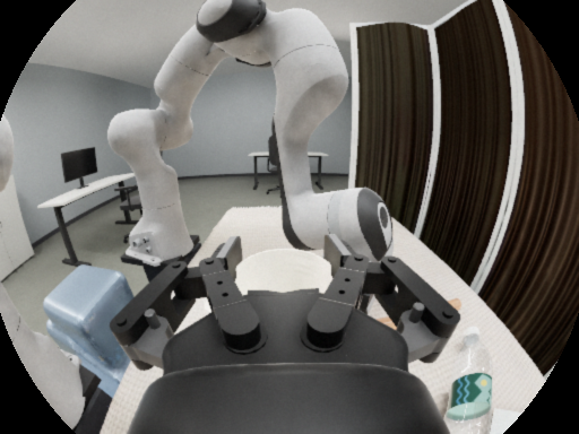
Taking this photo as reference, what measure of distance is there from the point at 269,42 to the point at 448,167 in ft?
3.000

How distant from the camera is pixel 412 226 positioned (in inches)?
39.21

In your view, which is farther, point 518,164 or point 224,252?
point 518,164

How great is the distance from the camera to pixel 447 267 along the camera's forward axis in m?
0.458

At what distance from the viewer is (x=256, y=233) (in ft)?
2.217

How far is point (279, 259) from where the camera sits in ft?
0.517

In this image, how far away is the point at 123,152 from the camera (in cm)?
33.7

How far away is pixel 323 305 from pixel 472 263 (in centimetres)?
87.7

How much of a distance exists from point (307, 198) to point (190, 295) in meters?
0.269

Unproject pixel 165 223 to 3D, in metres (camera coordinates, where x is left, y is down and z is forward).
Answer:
(0.311, 0.016, 0.464)

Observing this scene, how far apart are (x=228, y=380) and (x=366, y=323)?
5.6 centimetres

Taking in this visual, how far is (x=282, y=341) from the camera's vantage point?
5.8 cm

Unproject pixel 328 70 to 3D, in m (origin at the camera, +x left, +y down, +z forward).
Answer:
(-0.051, -0.192, 0.226)

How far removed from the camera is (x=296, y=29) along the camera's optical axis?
21.1cm

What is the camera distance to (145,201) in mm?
433

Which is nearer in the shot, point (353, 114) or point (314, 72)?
point (314, 72)

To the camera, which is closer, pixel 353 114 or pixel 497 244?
pixel 497 244
